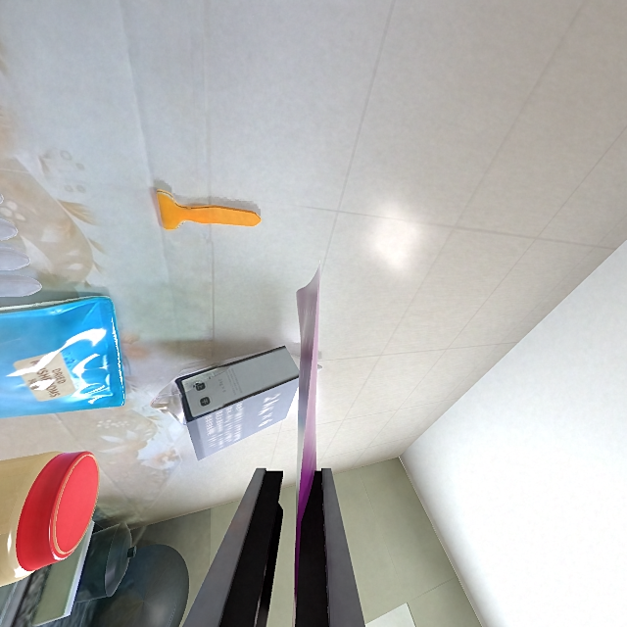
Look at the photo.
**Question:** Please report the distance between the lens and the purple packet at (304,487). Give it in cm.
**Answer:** The purple packet at (304,487) sits about 8.3 cm away.

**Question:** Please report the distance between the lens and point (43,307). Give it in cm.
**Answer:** Point (43,307) sits about 39.4 cm away.

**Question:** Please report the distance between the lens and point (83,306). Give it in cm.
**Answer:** Point (83,306) sits about 42.7 cm away.

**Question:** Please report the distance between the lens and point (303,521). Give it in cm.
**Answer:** Point (303,521) sits about 8.1 cm away.

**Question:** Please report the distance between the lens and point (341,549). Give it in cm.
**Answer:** Point (341,549) sits about 7.1 cm away.

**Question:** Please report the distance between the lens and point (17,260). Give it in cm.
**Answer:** Point (17,260) sits about 32.5 cm away.

